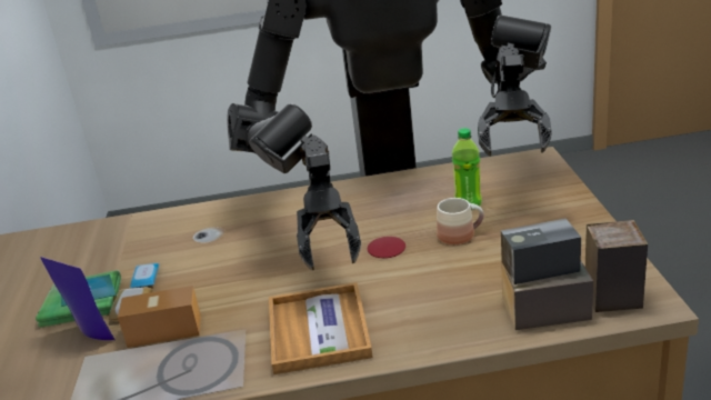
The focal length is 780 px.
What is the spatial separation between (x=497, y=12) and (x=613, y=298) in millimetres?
793

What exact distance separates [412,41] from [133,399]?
1.020 m

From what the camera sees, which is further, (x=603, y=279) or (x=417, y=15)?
(x=417, y=15)

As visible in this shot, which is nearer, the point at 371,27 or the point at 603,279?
the point at 603,279

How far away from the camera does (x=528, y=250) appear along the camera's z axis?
1.457 meters

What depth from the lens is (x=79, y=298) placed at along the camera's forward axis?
62.54 inches

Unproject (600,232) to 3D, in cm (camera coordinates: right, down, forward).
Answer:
(47.0, 6.3, 150.5)

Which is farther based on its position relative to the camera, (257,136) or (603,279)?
(257,136)

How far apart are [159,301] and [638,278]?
945 millimetres

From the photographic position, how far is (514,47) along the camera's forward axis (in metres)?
1.809

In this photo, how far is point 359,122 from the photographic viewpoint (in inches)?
84.67

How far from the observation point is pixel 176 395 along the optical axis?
1.460 m

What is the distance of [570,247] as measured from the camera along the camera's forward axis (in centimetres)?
146.9

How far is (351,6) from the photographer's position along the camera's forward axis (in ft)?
5.894

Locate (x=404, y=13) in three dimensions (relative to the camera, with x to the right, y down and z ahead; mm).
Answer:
(115, -433, 1825)

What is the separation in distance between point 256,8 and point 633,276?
7.207ft

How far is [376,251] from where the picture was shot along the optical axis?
180.7 cm
